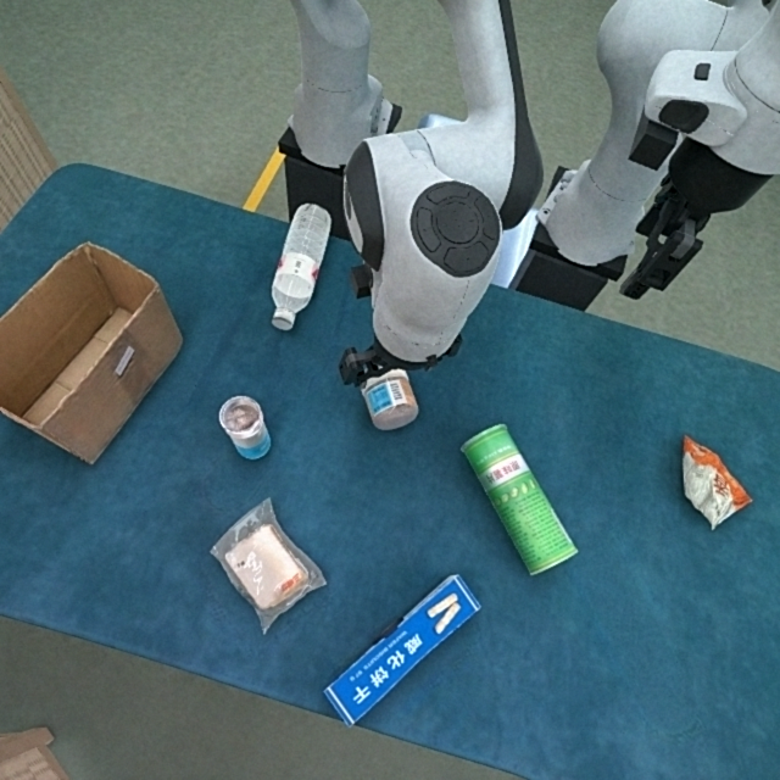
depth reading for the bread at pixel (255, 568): 64.4 cm
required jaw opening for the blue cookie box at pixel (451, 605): 5.2 cm
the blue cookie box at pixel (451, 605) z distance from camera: 66.0 cm
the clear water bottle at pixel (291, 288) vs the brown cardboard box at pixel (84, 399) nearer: The brown cardboard box
